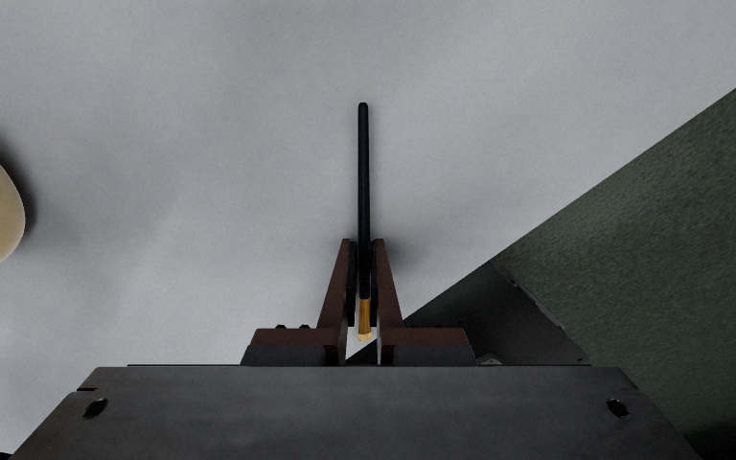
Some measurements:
**Question:** Need depth of point 198,394 from the camera. [centimeters] A rough figure will do. Number only.
**Answer:** 6

**Question:** Need depth of point 622,51 from the camera. [centimeters] A rough figure will do. Number only.
**Answer:** 10

**Question:** Need depth of the makeup brush at 362,154 from the camera. [centimeters] A rough figure will do. Number only.
**Answer:** 11

**Question:** Need depth of point 87,209 from the camera. [centimeters] A rough figure will do. Number only.
**Answer:** 13

**Question:** Need depth of point 168,411 from the camera. [centimeters] A rough figure will do. Number only.
**Answer:** 6

**Question:** Need depth of point 735,136 from the camera. [centimeters] A rough figure will do. Number only.
**Answer:** 72

